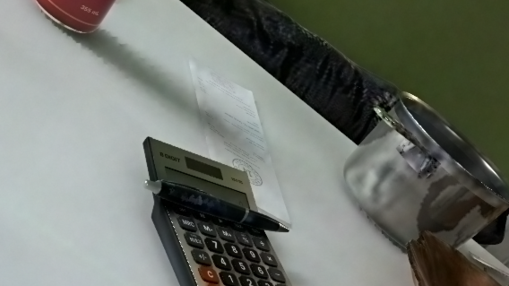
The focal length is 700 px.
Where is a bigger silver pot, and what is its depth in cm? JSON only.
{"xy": [429, 185], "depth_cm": 70.0}
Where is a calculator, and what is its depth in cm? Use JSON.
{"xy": [203, 258], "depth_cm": 43.7}
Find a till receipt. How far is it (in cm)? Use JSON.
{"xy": [236, 150], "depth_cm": 64.6}
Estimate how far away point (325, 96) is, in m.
1.30
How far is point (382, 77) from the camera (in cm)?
145.1
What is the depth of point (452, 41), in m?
1.40
